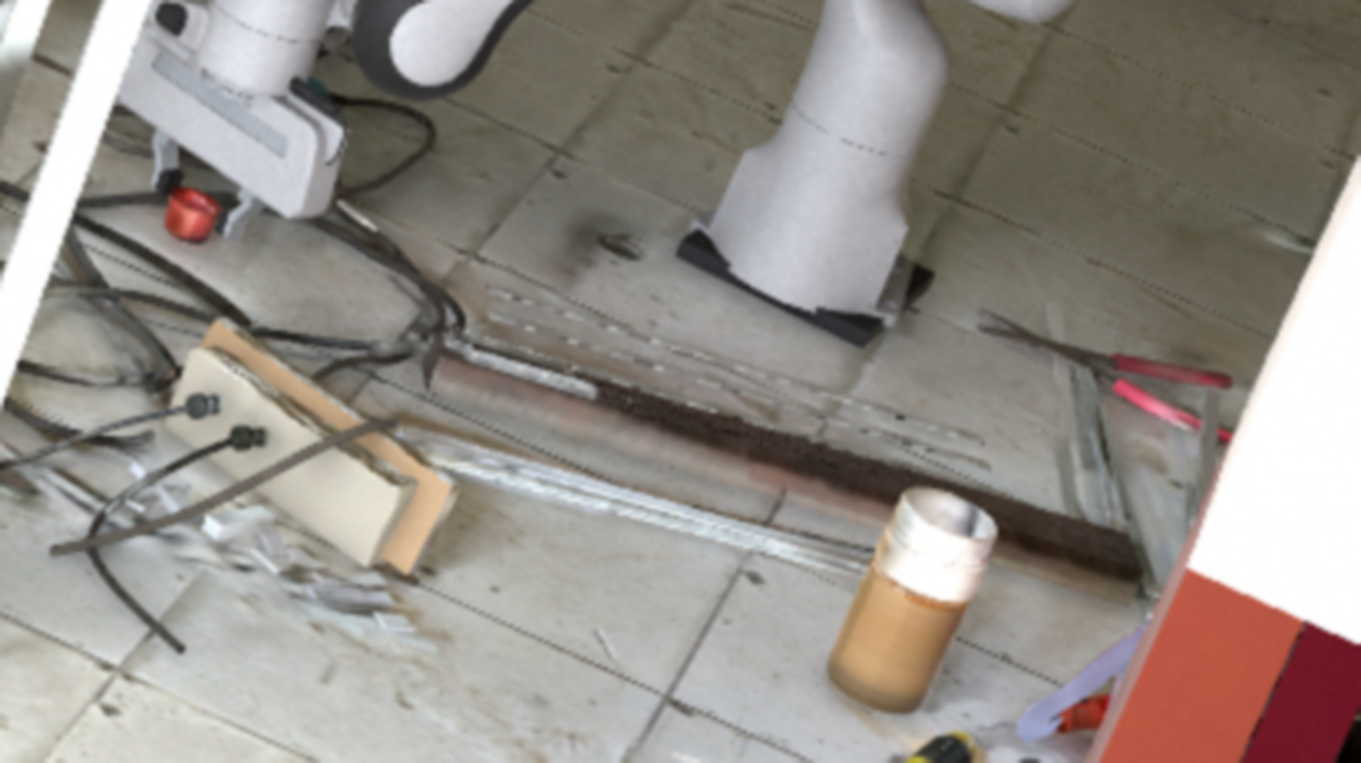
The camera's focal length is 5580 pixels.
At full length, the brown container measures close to 0.5 ft.
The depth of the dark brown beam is 13.5 ft.
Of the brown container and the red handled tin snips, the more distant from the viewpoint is the red handled tin snips.
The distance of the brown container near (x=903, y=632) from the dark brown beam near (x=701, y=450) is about 1.1 ft.
